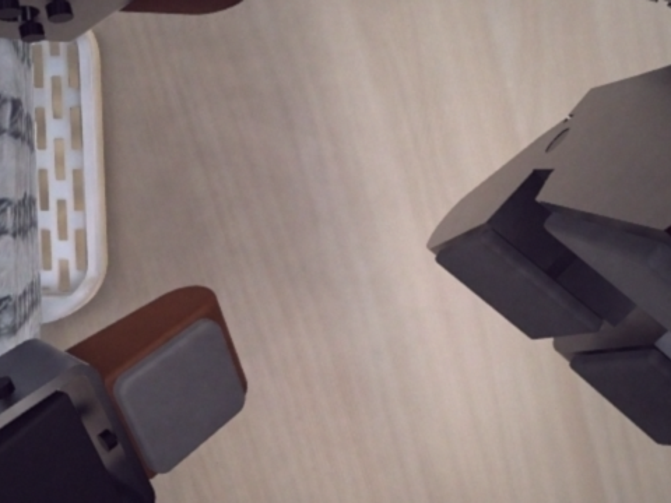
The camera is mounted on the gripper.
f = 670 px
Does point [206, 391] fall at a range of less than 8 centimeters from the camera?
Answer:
No
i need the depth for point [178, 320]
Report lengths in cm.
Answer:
12.8 centimeters
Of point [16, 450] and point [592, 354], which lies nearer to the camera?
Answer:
Point [16, 450]
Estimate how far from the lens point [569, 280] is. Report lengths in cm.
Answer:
11.5 centimeters
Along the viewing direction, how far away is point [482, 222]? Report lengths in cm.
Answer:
11.5 centimeters
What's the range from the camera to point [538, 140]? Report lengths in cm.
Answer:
12.2 centimeters
